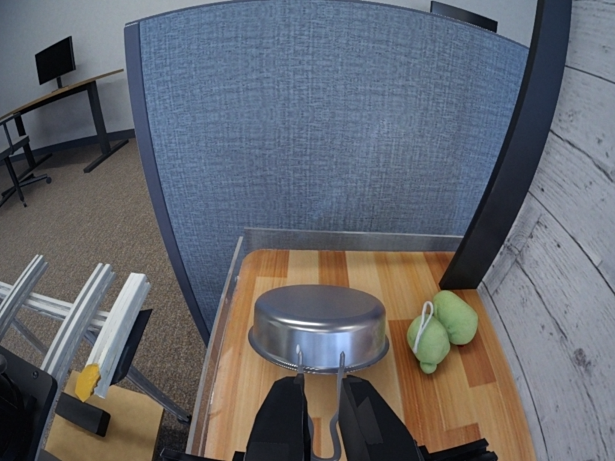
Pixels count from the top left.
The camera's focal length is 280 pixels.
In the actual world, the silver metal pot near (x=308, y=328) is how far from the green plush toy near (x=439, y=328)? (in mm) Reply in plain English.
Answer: Somewhere around 109 millimeters.
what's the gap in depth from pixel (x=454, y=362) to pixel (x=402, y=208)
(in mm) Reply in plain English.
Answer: Estimated 117 millimeters.
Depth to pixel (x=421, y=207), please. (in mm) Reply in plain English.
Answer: 302 millimeters from the camera.
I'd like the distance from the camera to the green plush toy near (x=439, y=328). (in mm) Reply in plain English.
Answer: 181 millimeters or so.
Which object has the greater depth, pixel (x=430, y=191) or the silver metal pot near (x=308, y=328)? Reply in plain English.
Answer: It's pixel (x=430, y=191).
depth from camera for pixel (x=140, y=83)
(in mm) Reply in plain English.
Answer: The camera is 213 millimeters from pixel (x=140, y=83).
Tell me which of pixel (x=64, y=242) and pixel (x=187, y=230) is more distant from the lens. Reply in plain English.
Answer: Pixel (x=64, y=242) is the more distant one.
